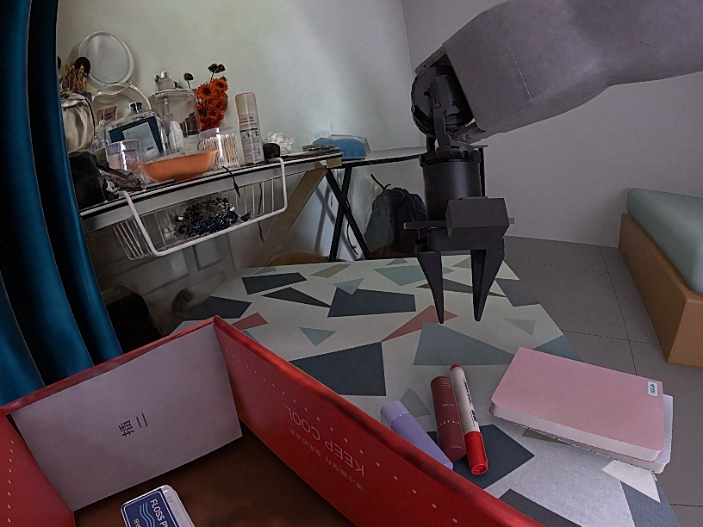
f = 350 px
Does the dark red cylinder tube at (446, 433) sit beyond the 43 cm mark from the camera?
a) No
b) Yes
a
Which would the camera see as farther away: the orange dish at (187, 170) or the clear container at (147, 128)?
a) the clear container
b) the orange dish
a
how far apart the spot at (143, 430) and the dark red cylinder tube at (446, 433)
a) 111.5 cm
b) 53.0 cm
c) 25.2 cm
c
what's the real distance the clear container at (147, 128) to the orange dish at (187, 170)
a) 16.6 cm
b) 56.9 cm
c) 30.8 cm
c
